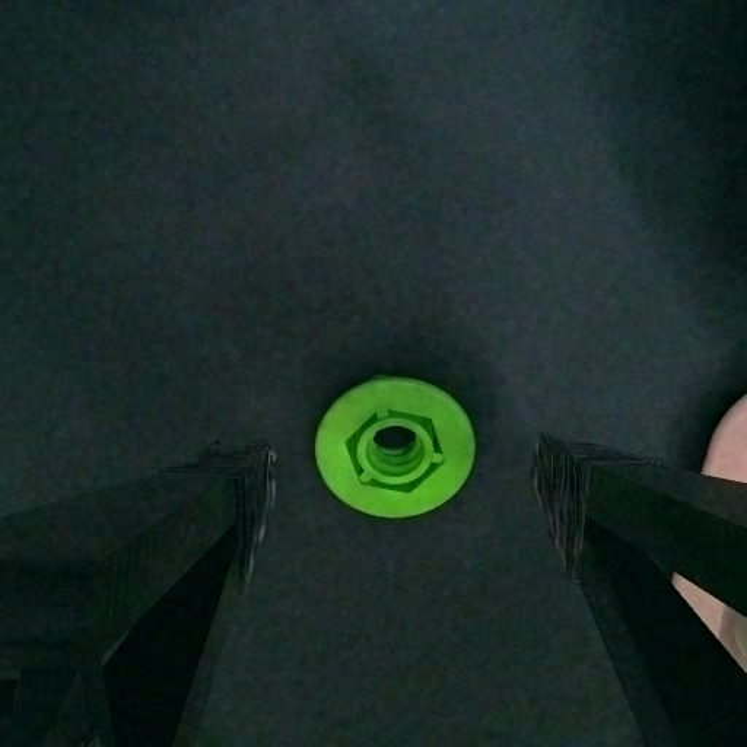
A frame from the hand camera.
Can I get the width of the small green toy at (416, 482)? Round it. It measures about 3 centimetres.
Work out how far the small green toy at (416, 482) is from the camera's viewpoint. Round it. Roughly 15 centimetres from the viewpoint.
